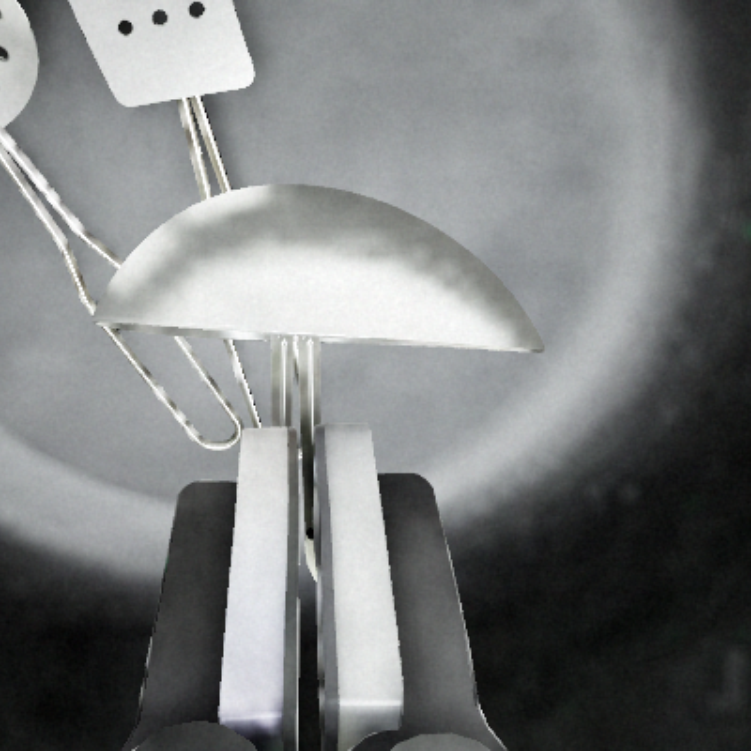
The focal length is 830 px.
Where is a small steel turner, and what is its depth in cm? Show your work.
Pixel: (211, 55)
Edge pixels: (127, 106), (247, 50)
Span in the image = sqrt((247 - 127)^2 + (106 - 50)^2) = 132 px
True span: about 2.8 cm
Depth = focal length * true span / span in the image = 830 * 2.8 / 132 = 17.6 cm
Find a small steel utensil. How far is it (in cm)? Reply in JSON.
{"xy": [321, 239], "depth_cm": 5.7}
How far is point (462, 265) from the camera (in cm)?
6.0
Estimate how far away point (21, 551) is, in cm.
24.2
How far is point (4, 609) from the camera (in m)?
0.23
